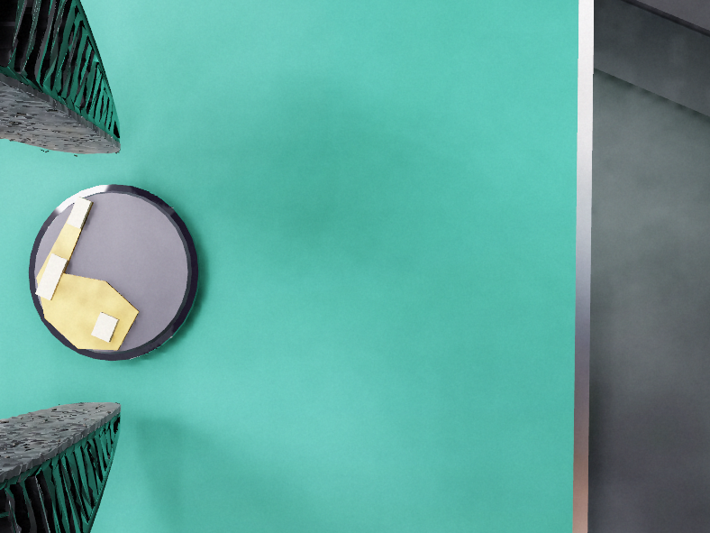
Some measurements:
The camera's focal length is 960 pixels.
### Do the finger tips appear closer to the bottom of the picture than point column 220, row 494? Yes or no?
No

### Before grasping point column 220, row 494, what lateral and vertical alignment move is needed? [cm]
2.1 right; 4.5 down

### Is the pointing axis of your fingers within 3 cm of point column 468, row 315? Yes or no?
No

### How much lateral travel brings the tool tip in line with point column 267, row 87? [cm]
3.1 right

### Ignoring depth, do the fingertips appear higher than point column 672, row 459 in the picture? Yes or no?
Yes

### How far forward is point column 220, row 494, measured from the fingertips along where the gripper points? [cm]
0.8

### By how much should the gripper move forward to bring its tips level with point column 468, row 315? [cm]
0.8

